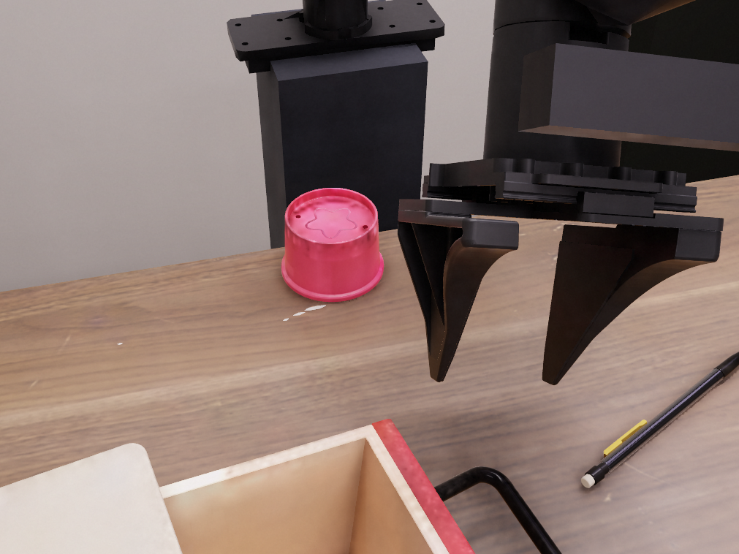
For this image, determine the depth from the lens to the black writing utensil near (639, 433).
It's 47.2 cm away.
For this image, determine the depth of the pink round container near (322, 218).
It's 56.0 cm away.
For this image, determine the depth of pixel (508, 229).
It's 32.1 cm away.
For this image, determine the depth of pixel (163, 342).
It's 53.1 cm away.
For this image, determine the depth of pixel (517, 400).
It's 49.9 cm away.
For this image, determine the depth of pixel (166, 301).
It's 55.8 cm away.
